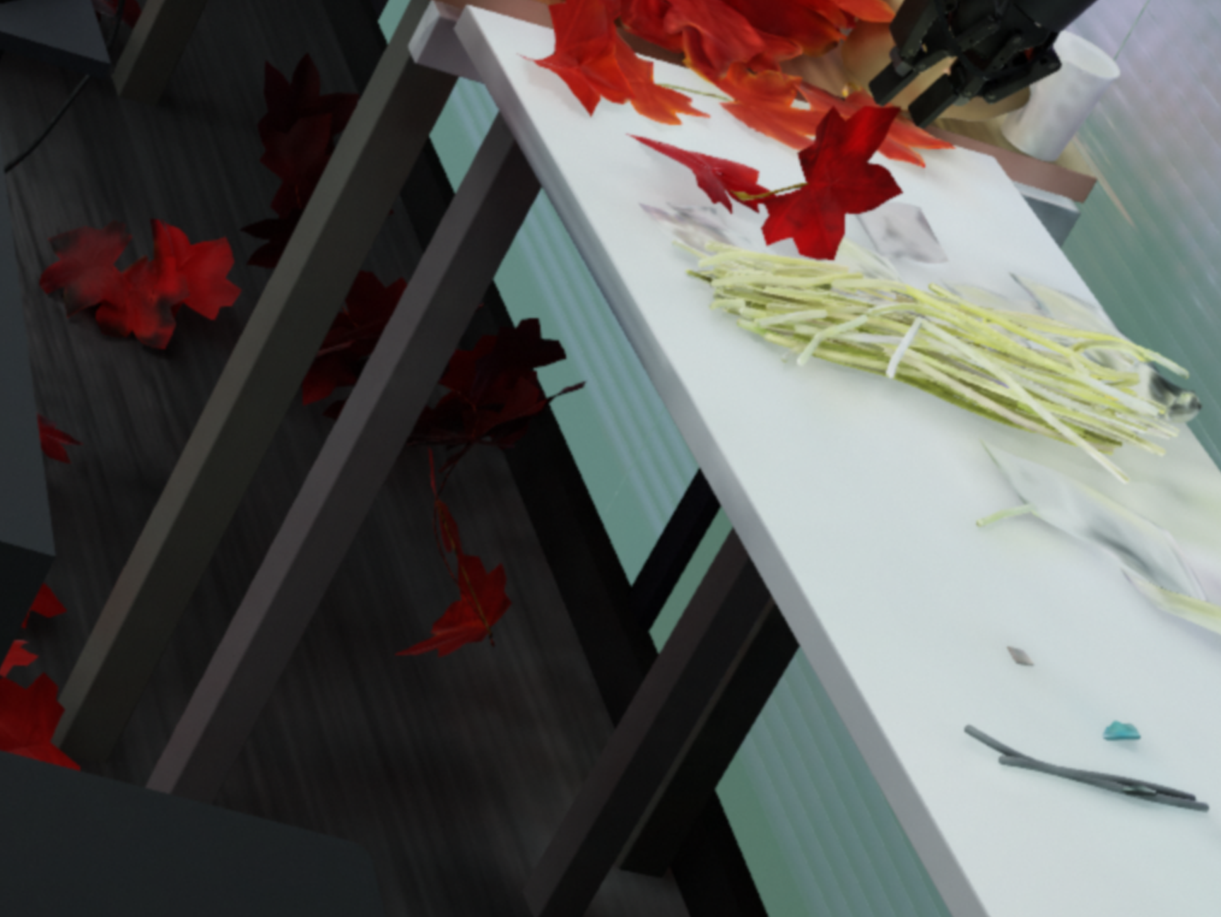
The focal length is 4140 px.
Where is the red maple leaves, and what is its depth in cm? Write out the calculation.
Position in the image: (153, 305)
Edges: (58, 257), (232, 302)
Size in the image = sqrt((232 - 58)^2 + (302 - 257)^2) = 180 px
Actual size ≈ 17.8 cm
Distance = focal length * actual size / size in the image = 4140 * 17.8 / 180 = 409.4 cm
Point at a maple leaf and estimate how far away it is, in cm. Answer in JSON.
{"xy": [696, 16], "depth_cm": 315.4}
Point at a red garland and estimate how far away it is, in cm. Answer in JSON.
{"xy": [503, 387], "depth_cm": 397.5}
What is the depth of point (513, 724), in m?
3.713
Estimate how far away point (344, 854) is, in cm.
257.8
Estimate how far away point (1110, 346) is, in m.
2.875
